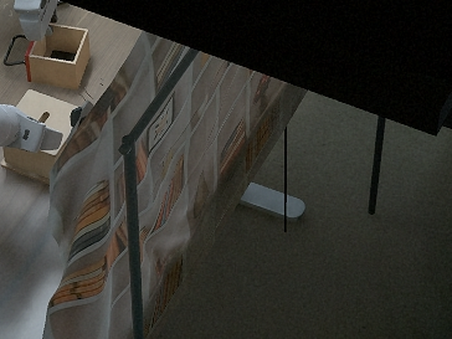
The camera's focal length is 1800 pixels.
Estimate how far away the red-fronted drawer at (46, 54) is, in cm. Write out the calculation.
Real span: about 14.5 cm
Edge pixels: (42, 84), (52, 23)
Span in the image = sqrt((52 - 42)^2 + (84 - 23)^2) = 62 px
Depth = focal length * real span / span in the image = 1800 * 14.5 / 62 = 421.0 cm
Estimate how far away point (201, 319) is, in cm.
481.5
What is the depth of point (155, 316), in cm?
390.6
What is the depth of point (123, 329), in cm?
369.9
